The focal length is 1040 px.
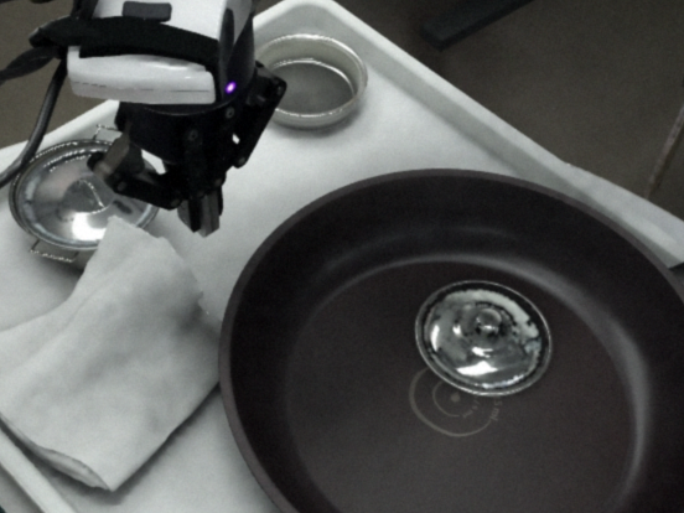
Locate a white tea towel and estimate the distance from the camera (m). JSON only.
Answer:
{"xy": [133, 352], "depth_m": 0.652}

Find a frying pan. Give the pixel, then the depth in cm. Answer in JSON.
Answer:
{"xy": [559, 476], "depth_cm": 64.8}

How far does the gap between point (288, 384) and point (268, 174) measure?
190 millimetres

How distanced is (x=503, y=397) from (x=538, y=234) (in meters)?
0.129

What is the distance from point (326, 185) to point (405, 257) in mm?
92

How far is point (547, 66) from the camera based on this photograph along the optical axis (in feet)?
6.590

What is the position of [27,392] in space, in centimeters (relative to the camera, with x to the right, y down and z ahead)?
(-18.7, 8.1, 62.1)

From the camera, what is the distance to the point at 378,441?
654 mm

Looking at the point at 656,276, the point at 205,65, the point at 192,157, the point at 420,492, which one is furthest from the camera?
the point at 656,276

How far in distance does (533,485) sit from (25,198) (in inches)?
15.33

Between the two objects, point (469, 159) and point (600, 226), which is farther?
point (469, 159)

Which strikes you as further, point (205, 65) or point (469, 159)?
point (469, 159)

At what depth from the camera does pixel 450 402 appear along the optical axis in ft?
2.214

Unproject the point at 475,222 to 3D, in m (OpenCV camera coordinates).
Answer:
(0.096, -0.025, 0.750)

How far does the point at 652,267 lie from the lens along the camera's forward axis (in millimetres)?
693

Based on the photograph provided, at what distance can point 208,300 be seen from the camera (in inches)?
28.28

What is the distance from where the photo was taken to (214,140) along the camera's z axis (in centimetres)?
57.9

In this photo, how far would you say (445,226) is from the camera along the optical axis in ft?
2.465

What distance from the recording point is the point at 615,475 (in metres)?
0.651
